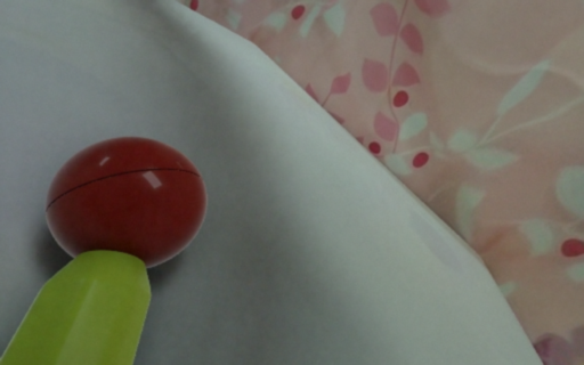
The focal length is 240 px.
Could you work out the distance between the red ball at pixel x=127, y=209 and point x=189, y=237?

1.8 cm.

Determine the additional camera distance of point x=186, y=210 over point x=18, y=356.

2.3 cm.

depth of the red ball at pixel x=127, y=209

4.8 cm.

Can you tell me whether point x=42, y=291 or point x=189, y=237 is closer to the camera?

Point x=42, y=291.

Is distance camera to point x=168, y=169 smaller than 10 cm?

Yes.

